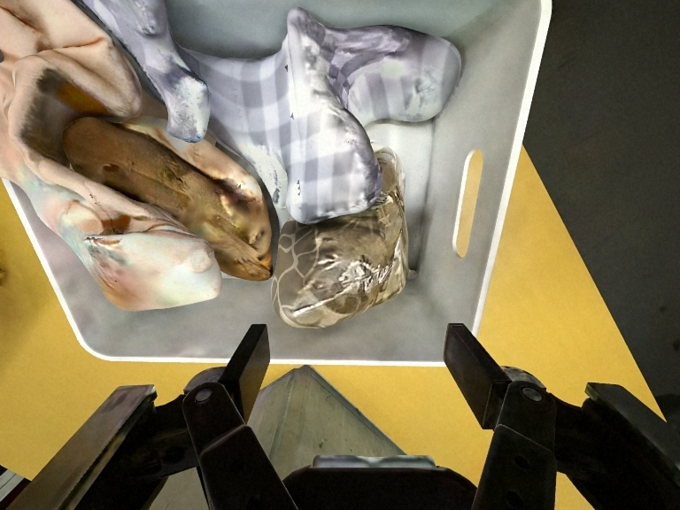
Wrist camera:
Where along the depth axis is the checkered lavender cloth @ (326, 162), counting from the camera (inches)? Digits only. 8.6
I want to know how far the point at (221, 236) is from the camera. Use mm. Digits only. 282
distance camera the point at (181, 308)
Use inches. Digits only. 12.8
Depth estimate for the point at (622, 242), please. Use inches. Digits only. 44.3
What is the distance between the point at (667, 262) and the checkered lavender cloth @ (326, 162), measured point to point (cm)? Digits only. 177.3
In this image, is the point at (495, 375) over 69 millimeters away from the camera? Yes.
